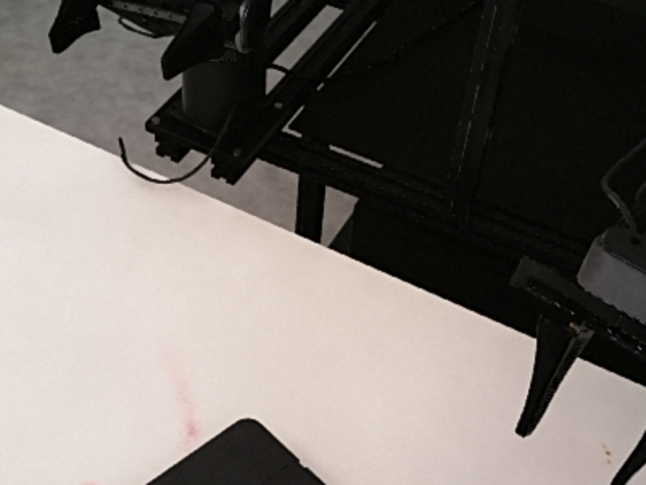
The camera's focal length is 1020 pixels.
The camera sees the surface at (409, 57) at a depth of 1341 millimeters.
A straight line from the surface at (418, 165) to the surface at (102, 126) would be 1305 millimeters long.
The nearer to the camera, of the surface at (102, 126) and the surface at (418, 165), is the surface at (418, 165).
The depth of the surface at (313, 426) is 908 millimeters.
Relative to the camera, the surface at (89, 26) is deeper than the surface at (561, 339) by 377 millimeters.
